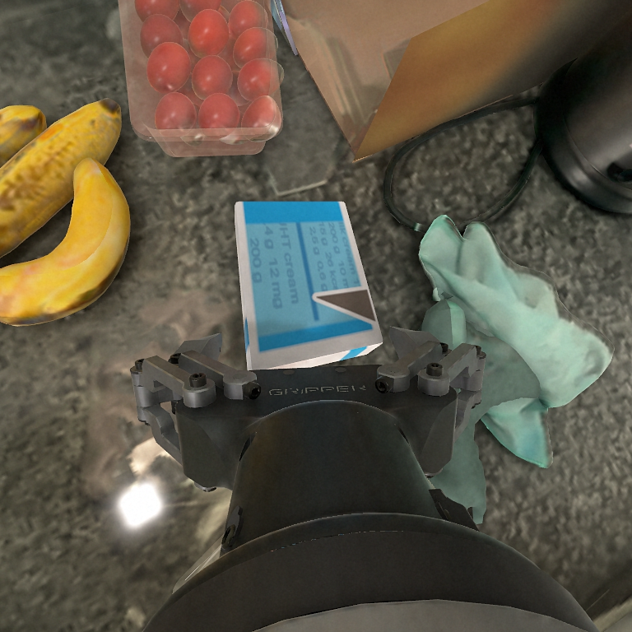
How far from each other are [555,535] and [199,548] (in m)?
0.252

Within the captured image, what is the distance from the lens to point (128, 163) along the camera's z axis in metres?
0.268

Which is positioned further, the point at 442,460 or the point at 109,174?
the point at 109,174

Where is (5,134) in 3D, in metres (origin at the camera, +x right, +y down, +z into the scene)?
(-0.191, -0.111, 0.231)

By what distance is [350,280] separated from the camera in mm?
235

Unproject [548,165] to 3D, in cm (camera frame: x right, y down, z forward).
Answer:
(20.5, -13.2, 33.1)

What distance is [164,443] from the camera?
0.474 ft

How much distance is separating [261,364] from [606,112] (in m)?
0.311

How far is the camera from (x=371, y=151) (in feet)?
0.959

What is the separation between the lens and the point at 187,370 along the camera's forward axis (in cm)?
14.6

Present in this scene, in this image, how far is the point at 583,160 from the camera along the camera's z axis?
1.011 ft

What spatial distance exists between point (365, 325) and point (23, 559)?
0.242 m

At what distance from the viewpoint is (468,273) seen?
26.5cm

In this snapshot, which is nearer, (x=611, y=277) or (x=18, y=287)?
(x=18, y=287)

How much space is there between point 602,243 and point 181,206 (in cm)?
35.1

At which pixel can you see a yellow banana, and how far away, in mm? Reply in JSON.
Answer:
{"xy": [93, 131], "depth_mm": 236}

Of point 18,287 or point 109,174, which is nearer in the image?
point 18,287

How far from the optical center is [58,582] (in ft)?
0.721
